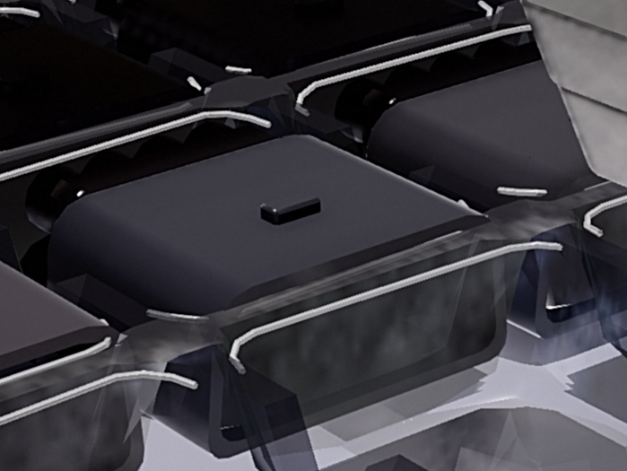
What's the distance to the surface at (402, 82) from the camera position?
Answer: approximately 16.7 inches
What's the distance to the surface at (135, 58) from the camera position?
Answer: approximately 17.9 inches
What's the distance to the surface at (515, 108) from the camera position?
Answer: approximately 16.2 inches
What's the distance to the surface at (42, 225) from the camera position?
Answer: approximately 15.5 inches
